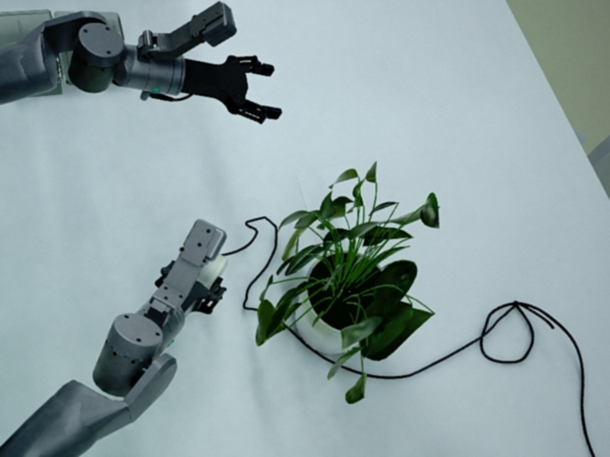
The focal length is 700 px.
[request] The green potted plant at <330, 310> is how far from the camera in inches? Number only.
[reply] 39.8
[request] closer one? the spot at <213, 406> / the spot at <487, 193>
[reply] spot at <213, 406>
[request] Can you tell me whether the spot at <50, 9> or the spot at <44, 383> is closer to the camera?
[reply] spot at <44, 383>
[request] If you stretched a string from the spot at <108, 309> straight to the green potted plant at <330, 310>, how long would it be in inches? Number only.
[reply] 13.5
